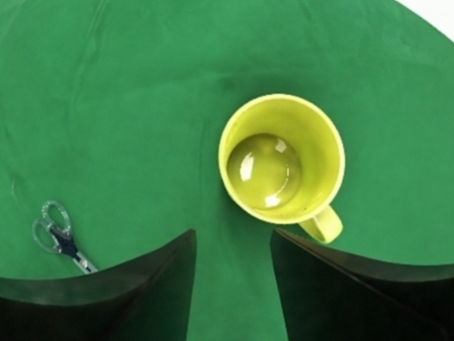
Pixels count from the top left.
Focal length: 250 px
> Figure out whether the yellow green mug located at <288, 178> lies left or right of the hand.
Right.
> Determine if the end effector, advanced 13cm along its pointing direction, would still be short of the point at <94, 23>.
Yes.
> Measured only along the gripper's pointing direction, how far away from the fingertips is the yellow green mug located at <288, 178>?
11.8cm.
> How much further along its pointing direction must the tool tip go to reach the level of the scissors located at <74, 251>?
6.3cm.
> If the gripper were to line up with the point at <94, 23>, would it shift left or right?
Left.
